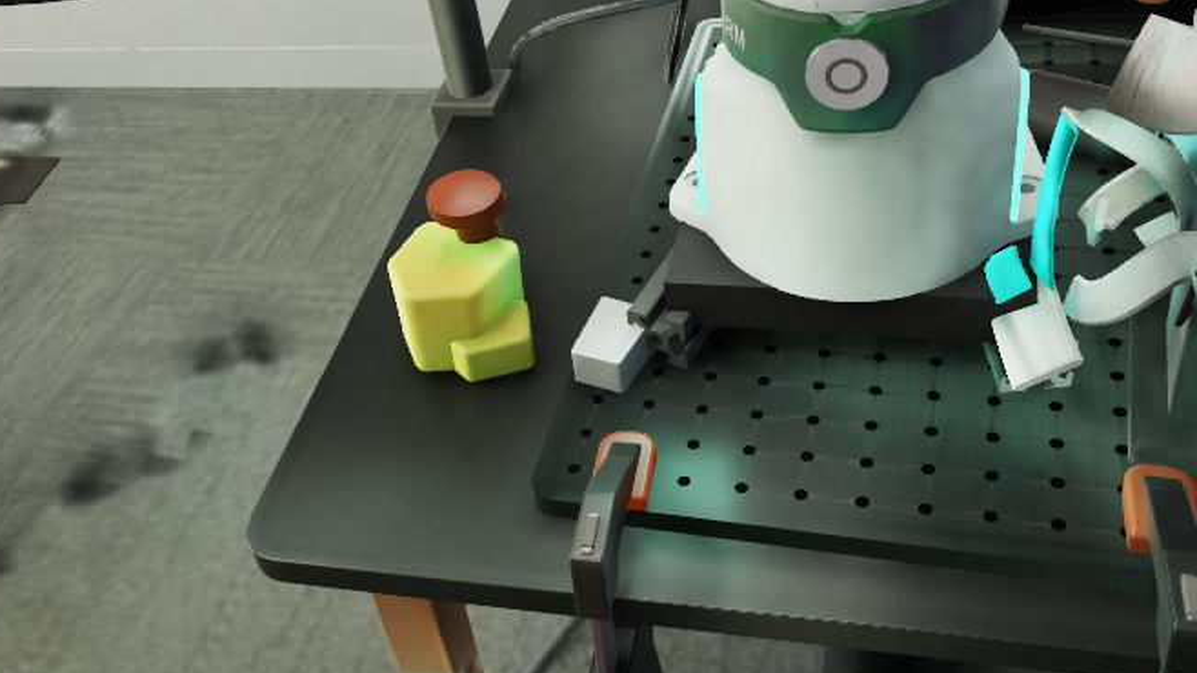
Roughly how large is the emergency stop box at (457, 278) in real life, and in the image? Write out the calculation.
True size: about 10.9 cm
Endpoints: (434, 181), (481, 379)
Size in pixels = sqrt((481 - 434)^2 + (379 - 181)^2) = 204 px
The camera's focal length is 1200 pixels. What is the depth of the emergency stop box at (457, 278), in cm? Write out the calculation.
Distance from the camera = focal length * true size / size in pixels = 1200 * 10.9 / 204 = 64.1 cm
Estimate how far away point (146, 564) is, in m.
1.760
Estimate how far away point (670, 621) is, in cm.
53.9
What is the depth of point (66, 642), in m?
1.678
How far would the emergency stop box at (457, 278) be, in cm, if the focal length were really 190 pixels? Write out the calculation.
Distance from the camera = focal length * true size / size in pixels = 190 * 10.9 / 204 = 10.2 cm
